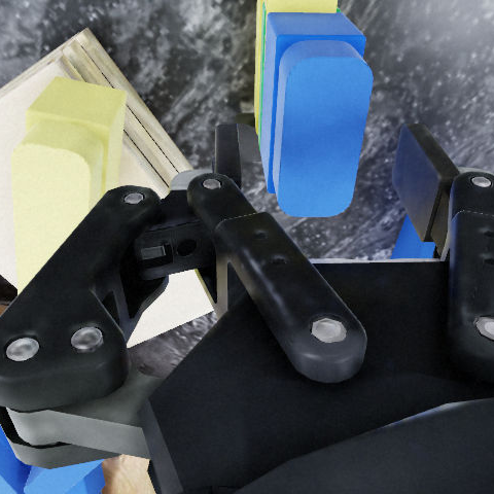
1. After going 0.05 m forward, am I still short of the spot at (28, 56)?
Yep.
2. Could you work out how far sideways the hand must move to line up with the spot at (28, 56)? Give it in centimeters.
Left: 13.8 cm.
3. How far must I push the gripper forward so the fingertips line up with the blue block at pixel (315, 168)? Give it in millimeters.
Approx. 6 mm.
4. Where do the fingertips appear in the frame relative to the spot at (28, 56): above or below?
Below.
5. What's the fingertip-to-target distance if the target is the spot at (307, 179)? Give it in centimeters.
Approx. 1.7 cm.
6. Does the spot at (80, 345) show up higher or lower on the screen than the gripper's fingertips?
Lower.
